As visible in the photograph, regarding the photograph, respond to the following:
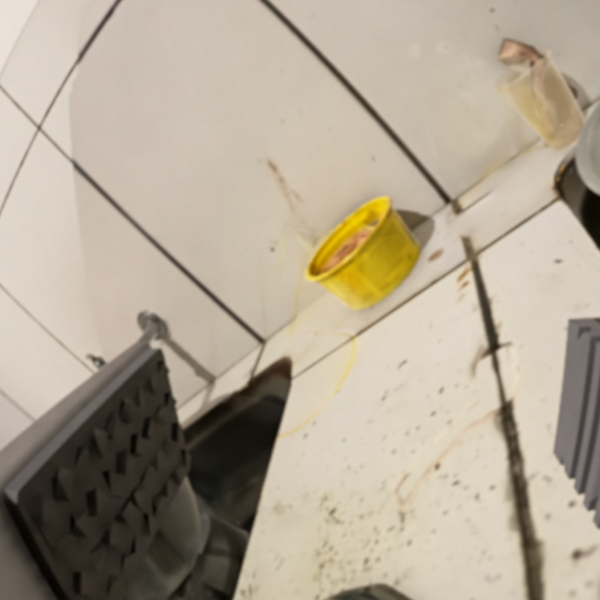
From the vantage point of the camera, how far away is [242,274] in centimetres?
62.6

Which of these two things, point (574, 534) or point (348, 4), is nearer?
point (574, 534)

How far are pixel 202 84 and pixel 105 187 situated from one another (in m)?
0.20

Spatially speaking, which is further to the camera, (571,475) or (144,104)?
(144,104)

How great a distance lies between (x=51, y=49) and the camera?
19.82 inches

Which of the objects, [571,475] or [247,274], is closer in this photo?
[571,475]

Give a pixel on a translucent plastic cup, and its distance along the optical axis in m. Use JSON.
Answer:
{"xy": [543, 81], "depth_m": 0.353}

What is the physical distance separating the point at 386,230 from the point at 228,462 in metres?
0.47

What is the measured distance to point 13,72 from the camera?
0.53 m

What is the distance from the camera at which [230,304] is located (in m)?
0.66

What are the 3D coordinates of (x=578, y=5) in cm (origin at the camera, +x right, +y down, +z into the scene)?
(27.0, -30.9, 35.6)

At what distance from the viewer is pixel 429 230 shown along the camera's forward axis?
19.54 inches

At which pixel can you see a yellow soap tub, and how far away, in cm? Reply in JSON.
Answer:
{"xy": [382, 254], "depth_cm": 43.6}

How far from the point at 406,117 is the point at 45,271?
23.74 inches

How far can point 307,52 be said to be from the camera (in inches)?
17.95

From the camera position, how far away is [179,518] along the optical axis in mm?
438

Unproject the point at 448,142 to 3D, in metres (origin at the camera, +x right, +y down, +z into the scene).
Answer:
(0.157, -0.173, 0.475)

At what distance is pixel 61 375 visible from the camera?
84.7 centimetres

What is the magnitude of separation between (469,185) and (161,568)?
1.716ft
